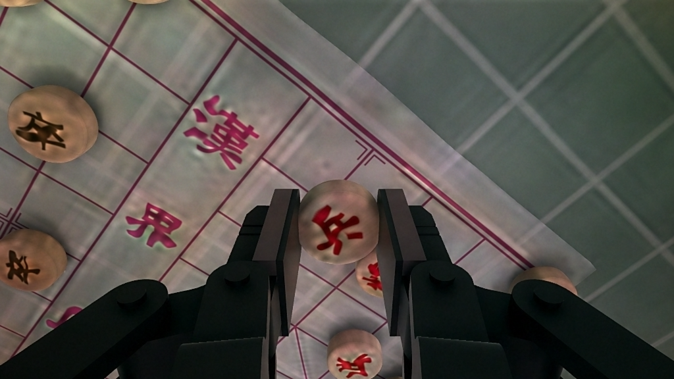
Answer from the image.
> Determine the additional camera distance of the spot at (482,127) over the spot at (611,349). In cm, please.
By about 8.4 cm.
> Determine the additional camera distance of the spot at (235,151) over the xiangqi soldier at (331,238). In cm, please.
By about 3.2 cm.
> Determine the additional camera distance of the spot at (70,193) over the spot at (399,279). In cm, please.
By about 7.0 cm.
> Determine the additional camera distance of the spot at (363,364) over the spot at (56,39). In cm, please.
By about 5.1 cm.
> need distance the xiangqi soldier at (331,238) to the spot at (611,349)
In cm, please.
Best guess: 7.2 cm.
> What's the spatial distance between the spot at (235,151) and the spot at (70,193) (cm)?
Roughly 6.8 cm.
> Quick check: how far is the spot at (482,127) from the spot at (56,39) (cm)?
Around 14.6 cm, point to point.
